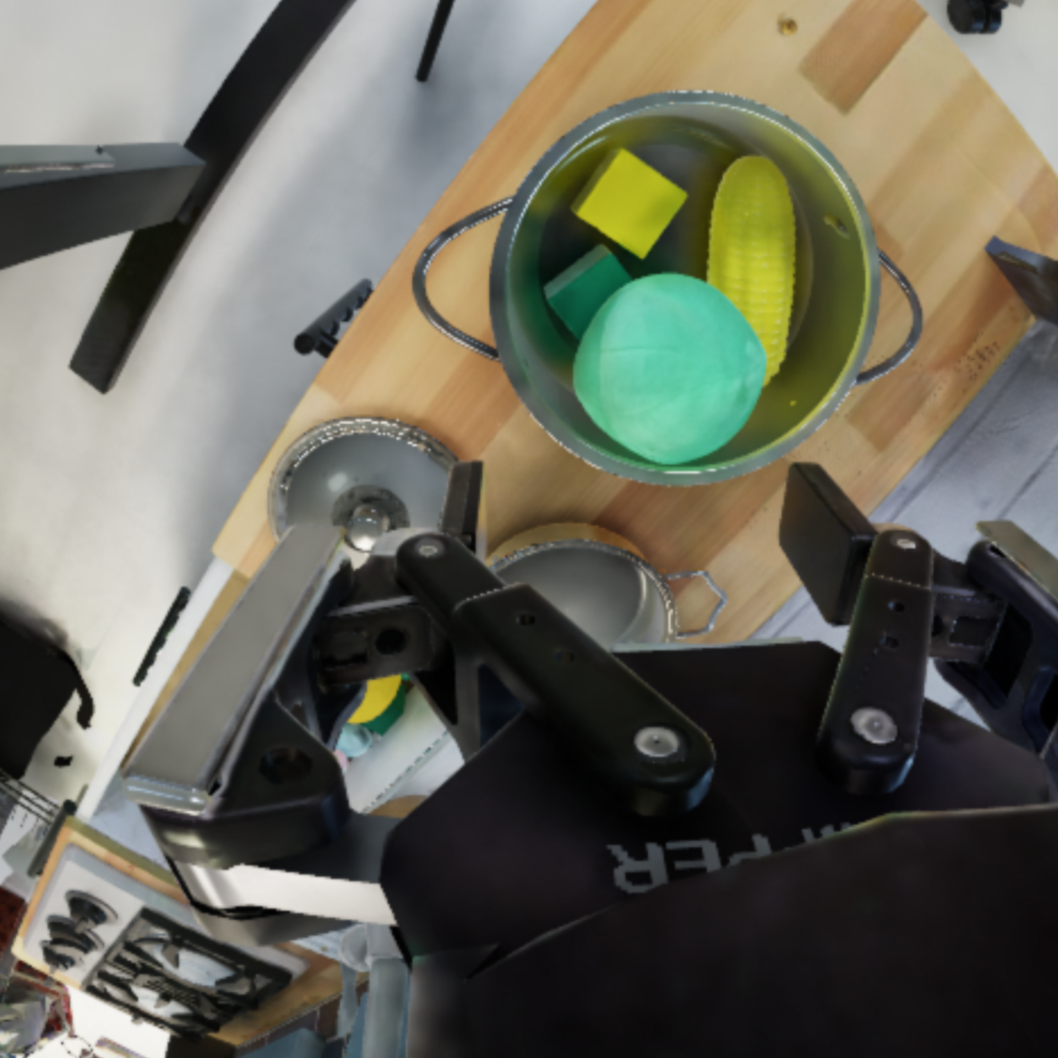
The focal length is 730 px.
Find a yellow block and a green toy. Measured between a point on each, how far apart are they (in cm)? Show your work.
Yellow block: at (635, 211), depth ≈ 24.6 cm
Green toy: at (689, 379), depth ≈ 22.0 cm
Offset across the image ≈ 6.4 cm
Depth offset = 24.6 − 22.0 = 2.6 cm
Distance = √(offset across the image² + depth offset²) = √(6.4² + 2.6²) = 6.9 cm
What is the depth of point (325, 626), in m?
0.109
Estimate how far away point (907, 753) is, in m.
0.068
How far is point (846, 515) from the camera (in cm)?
13.5
